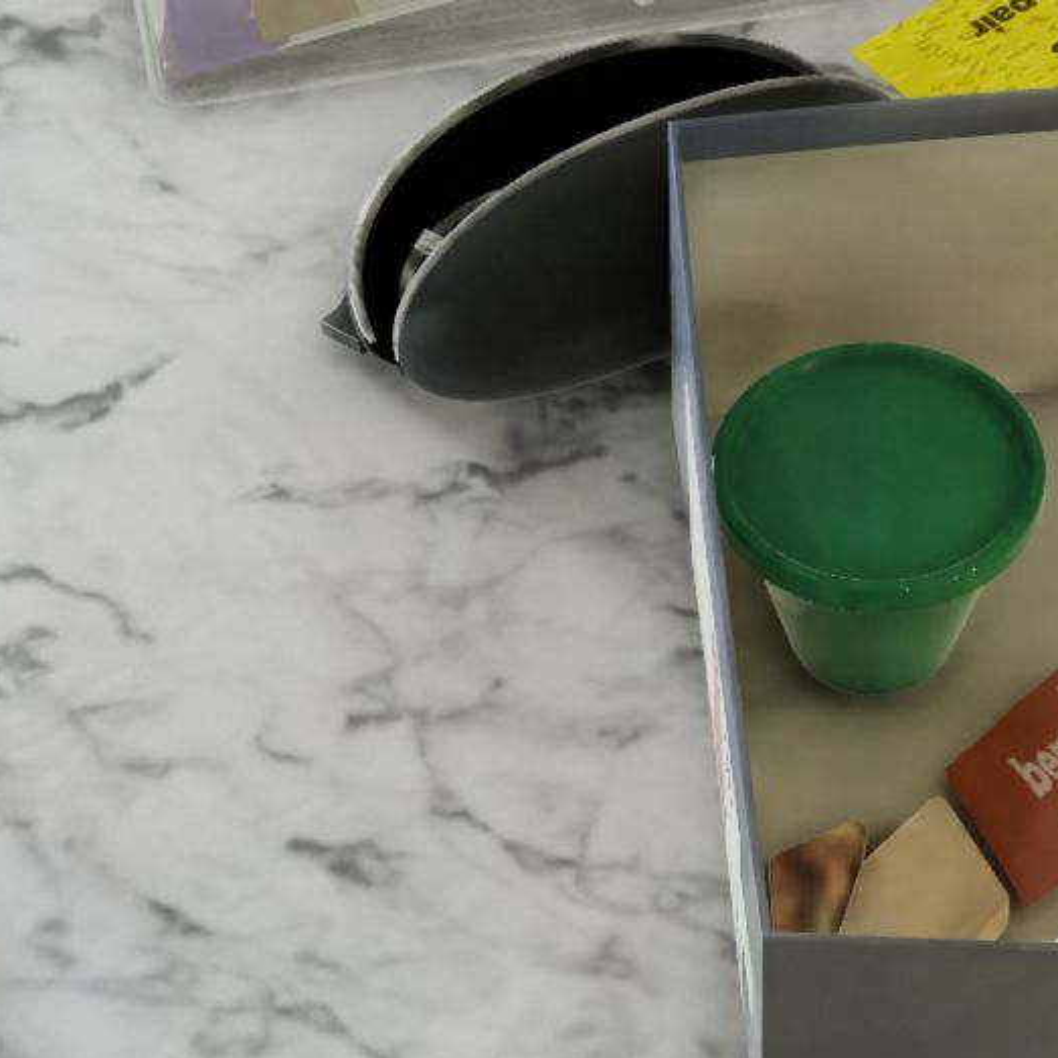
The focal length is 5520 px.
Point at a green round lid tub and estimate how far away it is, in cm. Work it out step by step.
Pixel: (891, 452)
Edge pixels: (778, 616), (960, 360)
Apparent size = sqrt((960 - 778)^2 + (616 - 360)^2) = 314 px
Actual size: about 8.4 cm
Depth = focal length * actual size / apparent size = 5520 * 8.4 / 314 = 147.7 cm
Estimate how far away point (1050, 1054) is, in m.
1.331
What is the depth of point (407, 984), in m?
1.435
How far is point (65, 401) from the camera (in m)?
1.574
